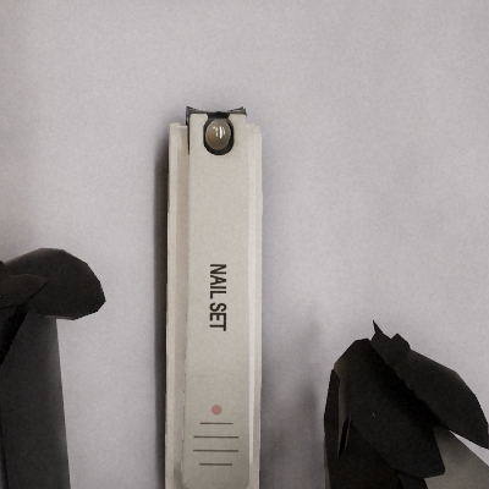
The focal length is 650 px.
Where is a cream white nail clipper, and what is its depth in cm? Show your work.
Pixel: (198, 214)
Edges: (167, 297), (261, 298)
Size in the image = √((261 − 167)² + (298 − 297)²) = 94 px
Real size ≈ 1.6 cm
Depth = focal length × real size / size in the image = 650 × 1.6 / 94 = 11.1 cm
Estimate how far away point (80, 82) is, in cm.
12.1
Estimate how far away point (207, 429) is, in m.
0.104
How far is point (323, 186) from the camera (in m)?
0.120
